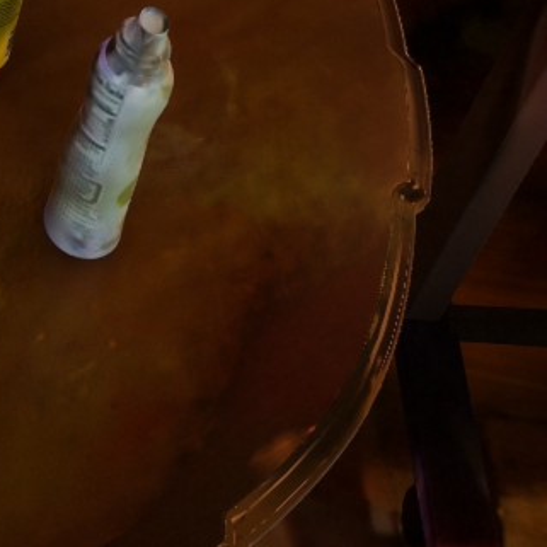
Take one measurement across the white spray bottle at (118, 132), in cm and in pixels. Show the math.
Actual size ≈ 4.9 cm
Edges: (75, 117), (146, 143)
Apparent size = √((146 - 75)² + (143 - 117)²) = 76 px
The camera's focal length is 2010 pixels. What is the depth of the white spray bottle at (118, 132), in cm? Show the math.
Distance = focal length × actual size / apparent size = 2010 × 4.9 / 76 = 129.6 cm
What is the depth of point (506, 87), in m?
1.926
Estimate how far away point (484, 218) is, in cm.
201.7
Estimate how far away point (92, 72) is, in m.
1.218
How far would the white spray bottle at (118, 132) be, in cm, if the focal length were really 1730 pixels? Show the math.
Distance = focal length × actual size / apparent size = 1730 × 4.9 / 76 = 111.5 cm
